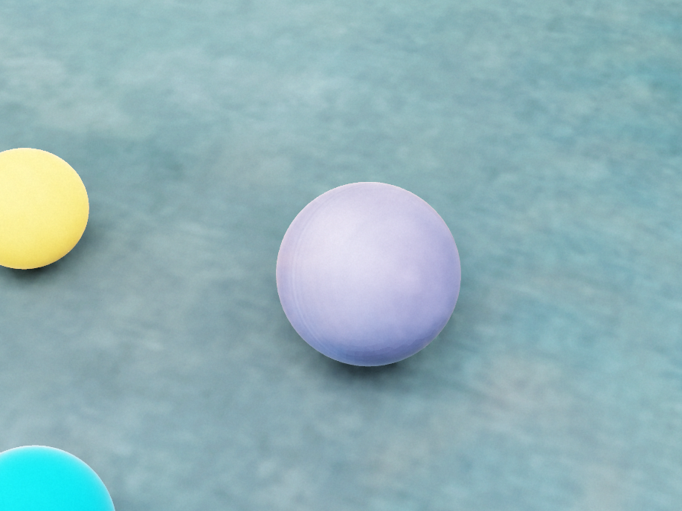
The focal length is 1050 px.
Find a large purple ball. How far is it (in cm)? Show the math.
Location: (390, 264)
Endpoints: (275, 274), (461, 274)
Size in pixels = 461 - 275 = 186 px
Actual size ≈ 6.2 cm
Depth = focal length × actual size / size in pixels = 1050 × 6.2 / 186 = 35.0 cm
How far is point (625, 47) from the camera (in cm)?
49.6
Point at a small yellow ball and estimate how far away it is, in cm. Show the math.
Location: (19, 198)
Endpoints: (24, 147), (24, 268)
Size in pixels = 268 - 147 = 121 px
Actual size ≈ 4.7 cm
Depth = focal length × actual size / size in pixels = 1050 × 4.7 / 121 = 40.8 cm
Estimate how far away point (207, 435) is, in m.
0.359
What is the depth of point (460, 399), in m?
0.361
